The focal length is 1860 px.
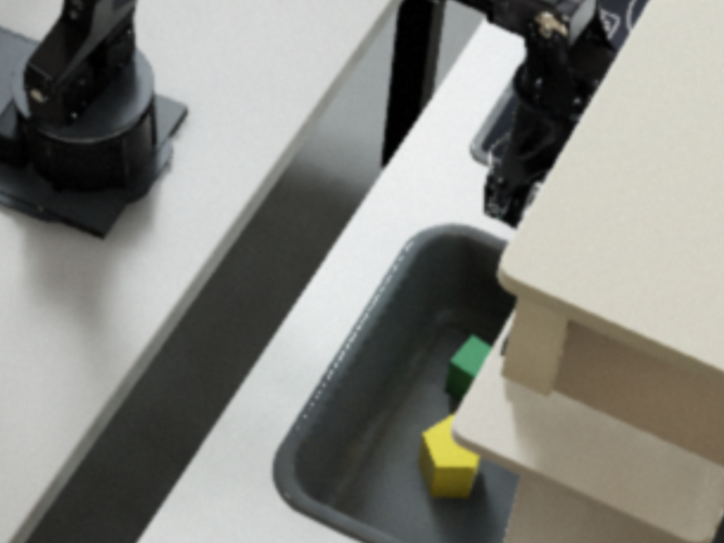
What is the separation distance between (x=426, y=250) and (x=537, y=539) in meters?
0.309

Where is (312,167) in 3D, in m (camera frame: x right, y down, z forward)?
(-0.053, -0.110, 1.969)

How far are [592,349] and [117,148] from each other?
0.599 m

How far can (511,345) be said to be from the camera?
834mm

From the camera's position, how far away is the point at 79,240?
135.5cm

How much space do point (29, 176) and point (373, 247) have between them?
29.8 cm

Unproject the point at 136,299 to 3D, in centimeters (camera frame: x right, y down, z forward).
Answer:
(-16.0, 2.0, 132.8)

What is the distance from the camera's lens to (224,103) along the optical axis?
1440 mm

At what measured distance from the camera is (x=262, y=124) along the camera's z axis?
4.690 feet

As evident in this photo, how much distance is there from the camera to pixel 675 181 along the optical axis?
29.74 inches

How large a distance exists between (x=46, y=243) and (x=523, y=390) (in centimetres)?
58.8

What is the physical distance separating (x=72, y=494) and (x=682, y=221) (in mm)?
1084

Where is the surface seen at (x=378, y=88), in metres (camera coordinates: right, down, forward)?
(0.018, -0.200, 2.038)

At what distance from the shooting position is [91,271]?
4.397 ft

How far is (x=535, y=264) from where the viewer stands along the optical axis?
0.727 m

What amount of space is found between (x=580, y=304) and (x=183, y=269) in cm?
66.5

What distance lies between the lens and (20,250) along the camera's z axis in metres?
1.347

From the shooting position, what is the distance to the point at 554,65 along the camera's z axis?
3.344ft
